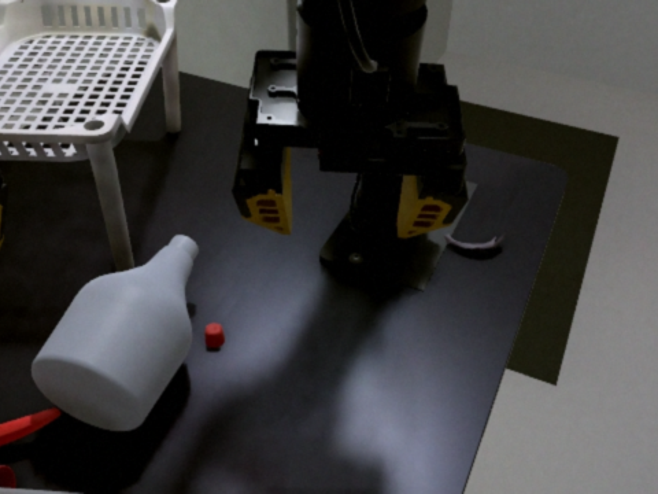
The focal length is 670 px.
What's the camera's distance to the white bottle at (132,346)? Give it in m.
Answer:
Roughly 0.445 m from the viewpoint.
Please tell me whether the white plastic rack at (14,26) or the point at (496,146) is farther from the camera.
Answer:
Farther: the point at (496,146)
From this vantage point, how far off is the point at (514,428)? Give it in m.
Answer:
Its depth is about 1.323 m.
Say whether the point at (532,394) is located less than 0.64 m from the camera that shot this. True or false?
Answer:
False
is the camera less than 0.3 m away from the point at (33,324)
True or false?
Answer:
False
